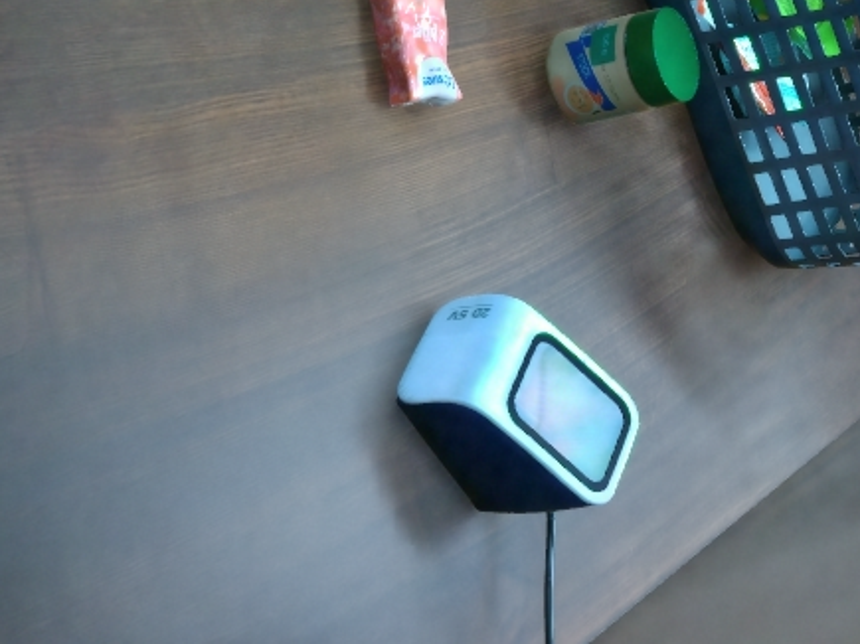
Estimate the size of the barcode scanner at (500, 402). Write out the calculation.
True size: about 14.4 cm
Edges: (425, 331), (606, 502)
Size in the image = sqrt((606 - 425)^2 + (502 - 331)^2) = 249 px
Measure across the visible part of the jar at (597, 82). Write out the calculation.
True size: about 6.5 cm
Edges: (585, 26), (606, 120)
Size in the image = sqrt((606 - 585)^2 + (120 - 26)^2) = 96 px
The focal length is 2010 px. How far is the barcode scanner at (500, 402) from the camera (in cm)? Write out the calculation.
Depth = focal length * true size / size in the image = 2010 * 14.4 / 249 = 116.2 cm
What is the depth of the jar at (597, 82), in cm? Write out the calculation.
Depth = focal length * true size / size in the image = 2010 * 6.5 / 96 = 136.1 cm
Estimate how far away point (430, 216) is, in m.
1.213
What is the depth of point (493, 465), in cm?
114.9
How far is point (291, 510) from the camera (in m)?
1.051
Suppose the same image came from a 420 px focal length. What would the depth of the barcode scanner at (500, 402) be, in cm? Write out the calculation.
Depth = focal length * true size / size in the image = 420 * 14.4 / 249 = 24.3 cm
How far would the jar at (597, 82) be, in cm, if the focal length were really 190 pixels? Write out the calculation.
Depth = focal length * true size / size in the image = 190 * 6.5 / 96 = 12.9 cm
